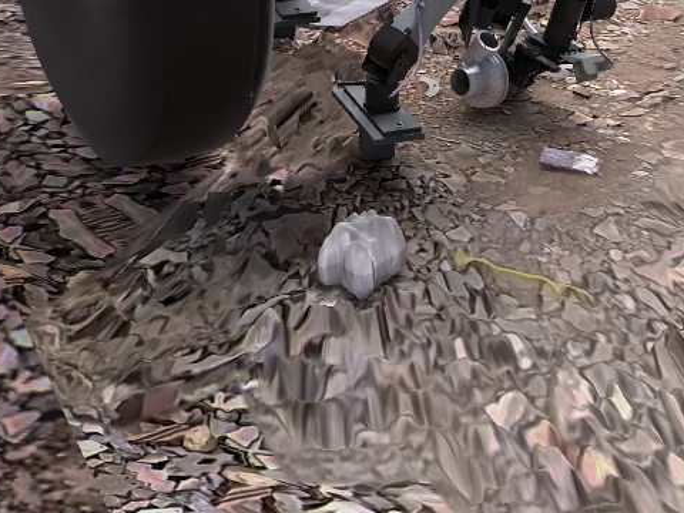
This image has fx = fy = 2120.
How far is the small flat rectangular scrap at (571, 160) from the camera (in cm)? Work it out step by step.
True size ~ 11.6 cm
Edge pixels: (541, 155), (602, 166)
Size in the image = sqrt((602 - 541)**2 + (166 - 155)**2) = 62 px
Distance from the camera = focal length * true size / size in the image = 2120 * 11.6 / 62 = 396.6 cm
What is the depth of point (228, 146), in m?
3.900
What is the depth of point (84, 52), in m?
3.751
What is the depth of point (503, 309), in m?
3.480
